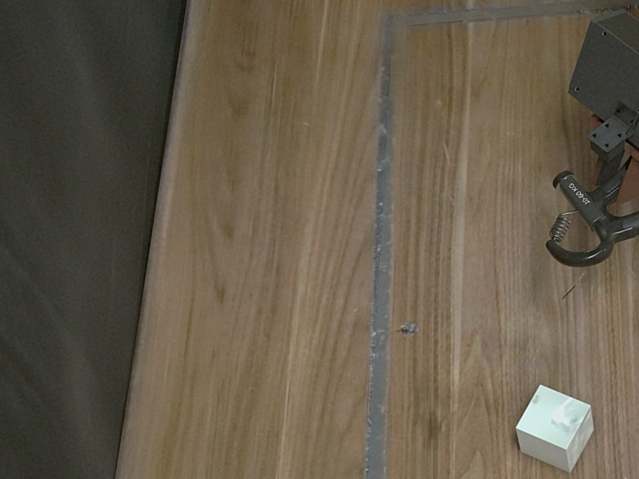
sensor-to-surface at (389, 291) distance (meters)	1.83
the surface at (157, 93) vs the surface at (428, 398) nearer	surface at (428, 398)
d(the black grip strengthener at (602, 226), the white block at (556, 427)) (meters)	0.19
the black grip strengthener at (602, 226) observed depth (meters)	1.63
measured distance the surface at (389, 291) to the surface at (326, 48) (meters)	0.35
